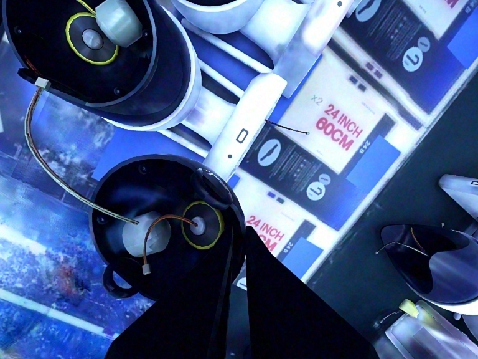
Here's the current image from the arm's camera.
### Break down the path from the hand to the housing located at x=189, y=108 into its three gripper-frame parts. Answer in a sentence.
To land the fingertips on the housing located at x=189, y=108, translate the gripper 0.051 meters to the left, 0.047 meters up and 0.137 meters forward.

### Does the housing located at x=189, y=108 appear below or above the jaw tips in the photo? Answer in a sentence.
The housing located at x=189, y=108 appears above the jaw tips in the photo.

